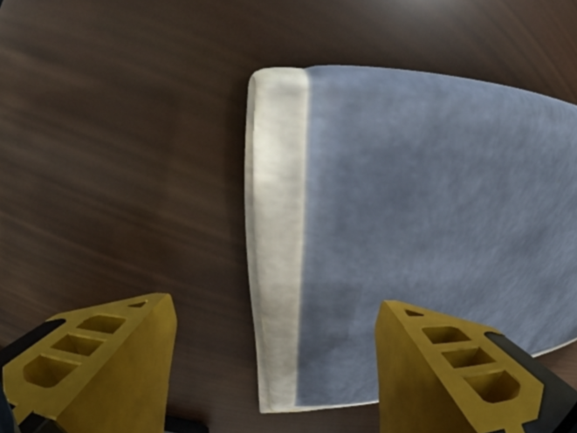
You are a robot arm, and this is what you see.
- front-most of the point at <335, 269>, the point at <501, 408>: The point at <501, 408>.
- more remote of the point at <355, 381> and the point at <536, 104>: The point at <355, 381>.
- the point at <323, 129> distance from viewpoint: 0.080 meters.
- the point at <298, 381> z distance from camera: 0.143 meters.
